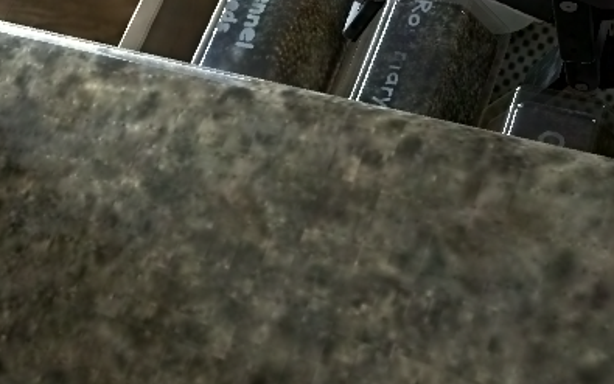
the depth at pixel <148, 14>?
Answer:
42.4 centimeters
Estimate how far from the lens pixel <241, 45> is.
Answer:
42.0 centimeters
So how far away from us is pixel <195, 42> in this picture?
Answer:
46.2 centimeters
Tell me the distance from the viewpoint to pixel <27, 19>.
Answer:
155.6 centimeters
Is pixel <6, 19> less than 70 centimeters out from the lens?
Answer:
no
